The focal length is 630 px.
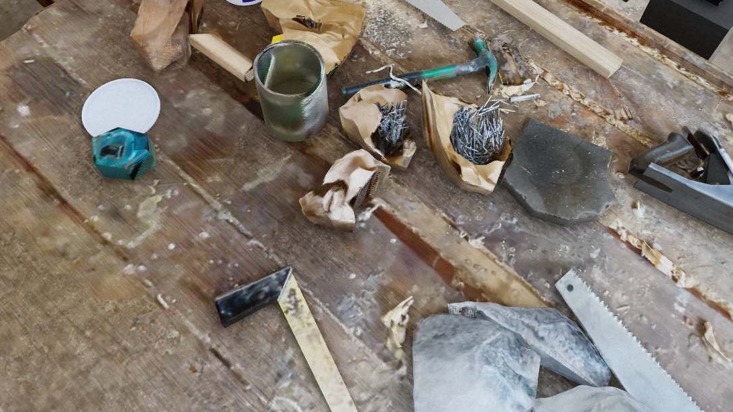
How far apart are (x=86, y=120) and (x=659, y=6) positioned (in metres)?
1.008

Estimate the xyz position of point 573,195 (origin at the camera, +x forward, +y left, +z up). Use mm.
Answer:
(905, -293, 14)

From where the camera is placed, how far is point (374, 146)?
92.8 centimetres

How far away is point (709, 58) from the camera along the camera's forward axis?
1.148m

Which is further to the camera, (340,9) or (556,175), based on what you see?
(340,9)

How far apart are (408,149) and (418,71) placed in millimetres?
149

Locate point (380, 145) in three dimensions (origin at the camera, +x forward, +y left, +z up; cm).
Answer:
(93.4, -2.1, 9.1)

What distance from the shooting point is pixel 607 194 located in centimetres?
90.6

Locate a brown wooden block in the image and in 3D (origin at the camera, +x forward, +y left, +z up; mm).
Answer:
(169, 10), at (1040, 329, 327)

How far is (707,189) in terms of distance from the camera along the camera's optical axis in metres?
0.870

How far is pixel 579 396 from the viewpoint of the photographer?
2.461 feet

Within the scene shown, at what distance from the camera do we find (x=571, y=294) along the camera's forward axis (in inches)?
33.59

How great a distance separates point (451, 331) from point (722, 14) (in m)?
0.759

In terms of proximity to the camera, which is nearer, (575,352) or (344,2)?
(575,352)

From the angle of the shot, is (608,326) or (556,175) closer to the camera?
(608,326)

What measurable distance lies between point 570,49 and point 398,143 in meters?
0.344

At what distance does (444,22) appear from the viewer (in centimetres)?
108.3

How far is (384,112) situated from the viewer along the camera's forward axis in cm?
97.4

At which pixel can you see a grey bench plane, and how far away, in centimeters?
(725, 212), 87.4 centimeters

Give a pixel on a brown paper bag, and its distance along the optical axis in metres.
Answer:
[308,23], 1.062 metres
